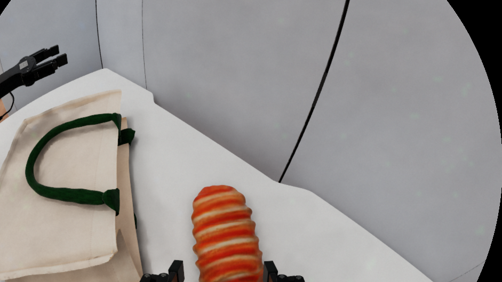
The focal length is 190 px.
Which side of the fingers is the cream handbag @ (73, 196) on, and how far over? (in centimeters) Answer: left 14.4 cm
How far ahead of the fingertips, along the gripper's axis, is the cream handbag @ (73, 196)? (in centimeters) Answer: about 0.9 cm
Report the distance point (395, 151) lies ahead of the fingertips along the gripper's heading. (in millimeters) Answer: about 27 mm
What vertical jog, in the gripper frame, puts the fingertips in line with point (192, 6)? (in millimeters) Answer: up 334 mm
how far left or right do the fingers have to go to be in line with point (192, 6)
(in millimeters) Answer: left 53 mm
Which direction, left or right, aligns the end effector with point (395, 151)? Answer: right
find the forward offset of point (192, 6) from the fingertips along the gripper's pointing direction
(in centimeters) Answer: about 8.6 cm
